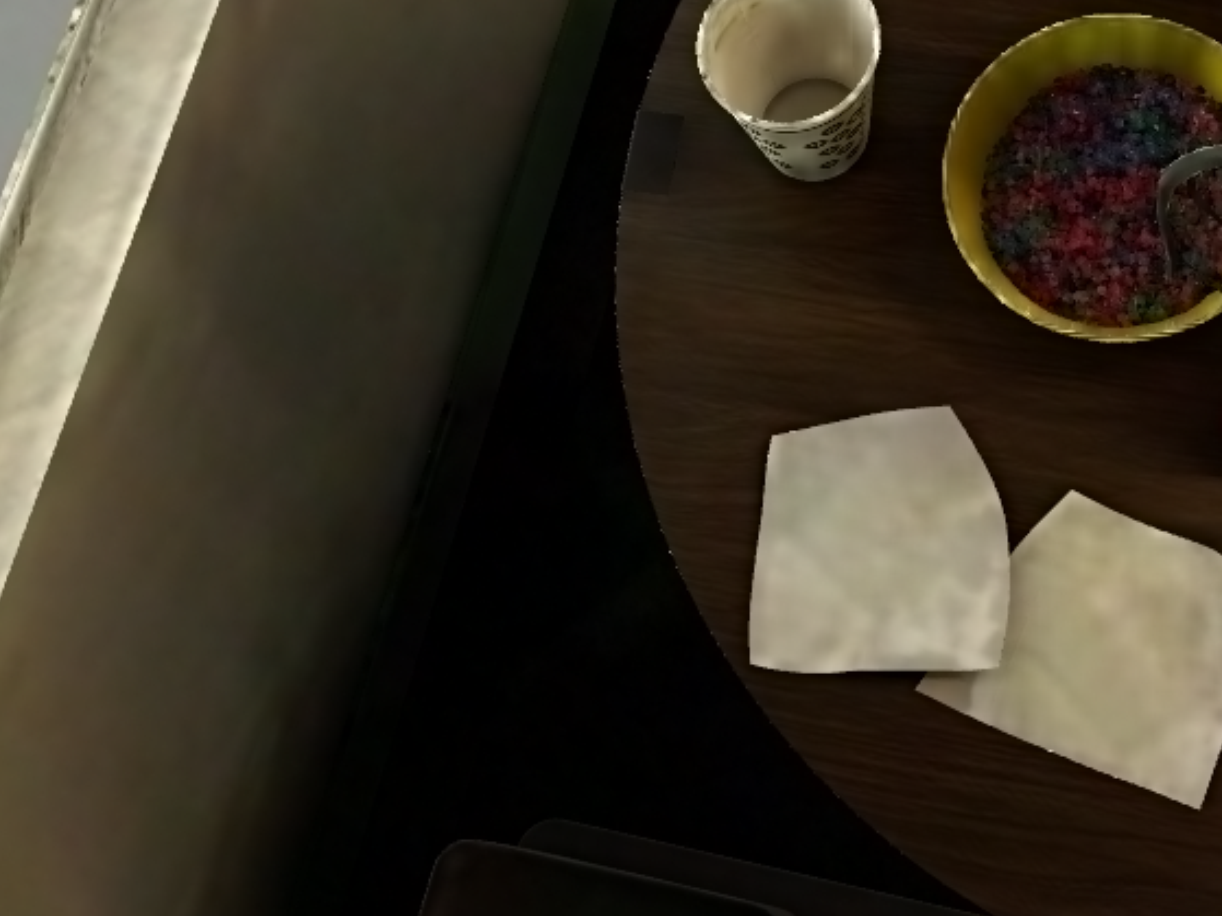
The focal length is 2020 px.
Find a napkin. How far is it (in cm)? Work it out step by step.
Position in the image: (1105, 626)
Edge pixels: (1055, 753), (1151, 527)
Apparent size = √((1151 − 1055)² + (753 − 527)²) = 246 px
True size ≈ 12.2 cm
Distance from the camera = focal length × true size / apparent size = 2020 × 12.2 / 246 = 100.2 cm
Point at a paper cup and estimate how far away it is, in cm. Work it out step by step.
Position in the image: (759, 62)
Edge pixels: (739, 120), (870, 2)
Apparent size = √((870 − 739)² + (120 − 2)²) = 176 px
True size ≈ 8.8 cm
Distance from the camera = focal length × true size / apparent size = 2020 × 8.8 / 176 = 101.0 cm
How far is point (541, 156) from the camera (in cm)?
218.6
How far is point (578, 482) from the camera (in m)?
2.16
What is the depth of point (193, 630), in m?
1.58
